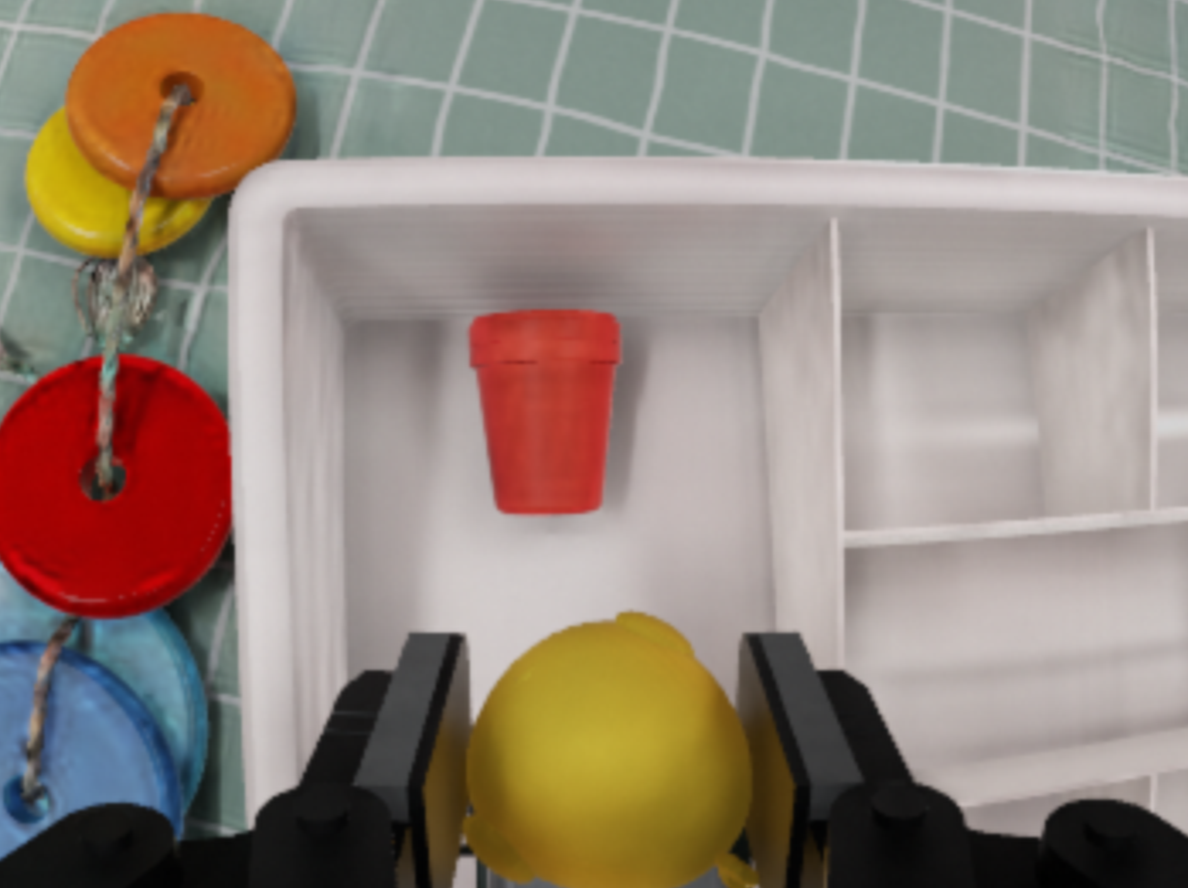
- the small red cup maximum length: 3.4 cm
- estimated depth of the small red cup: 18.5 cm
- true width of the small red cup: 2.3 cm
